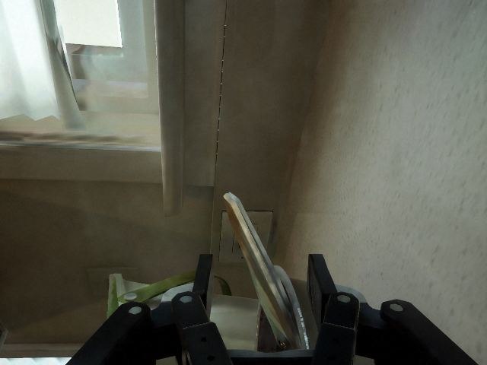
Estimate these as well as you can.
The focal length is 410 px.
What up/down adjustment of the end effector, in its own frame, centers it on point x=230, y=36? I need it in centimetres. Up by 11.5 centimetres
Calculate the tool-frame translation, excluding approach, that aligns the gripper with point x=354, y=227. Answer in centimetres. Right by 8.3 centimetres; down by 3.5 centimetres
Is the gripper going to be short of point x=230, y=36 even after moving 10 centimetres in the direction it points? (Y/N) Y
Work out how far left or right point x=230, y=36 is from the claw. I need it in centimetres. Left by 2.2 centimetres
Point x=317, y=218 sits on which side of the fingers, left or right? Right
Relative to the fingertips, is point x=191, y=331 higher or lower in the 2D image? Lower
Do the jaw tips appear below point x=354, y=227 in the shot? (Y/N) Y
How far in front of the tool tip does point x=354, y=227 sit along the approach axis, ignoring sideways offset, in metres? 0.124 metres
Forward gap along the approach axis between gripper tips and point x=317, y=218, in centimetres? 22.4 centimetres
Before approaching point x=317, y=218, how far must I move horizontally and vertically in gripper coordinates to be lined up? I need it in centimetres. Right by 7.1 centimetres; down by 7.1 centimetres
